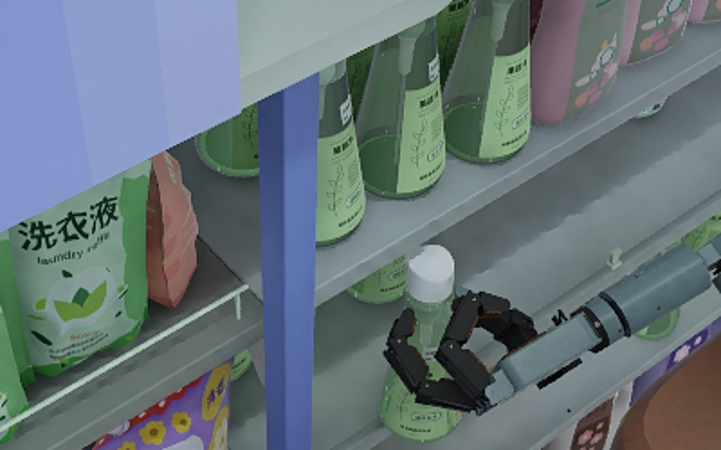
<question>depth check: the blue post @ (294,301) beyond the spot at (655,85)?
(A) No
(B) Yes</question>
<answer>A</answer>
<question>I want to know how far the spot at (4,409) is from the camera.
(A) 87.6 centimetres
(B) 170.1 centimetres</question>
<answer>A</answer>
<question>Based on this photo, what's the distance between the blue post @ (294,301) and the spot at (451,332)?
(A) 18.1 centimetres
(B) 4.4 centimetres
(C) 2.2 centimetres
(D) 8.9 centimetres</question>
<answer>A</answer>
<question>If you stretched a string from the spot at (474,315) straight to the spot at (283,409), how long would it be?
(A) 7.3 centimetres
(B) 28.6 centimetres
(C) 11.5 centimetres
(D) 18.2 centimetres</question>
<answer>D</answer>
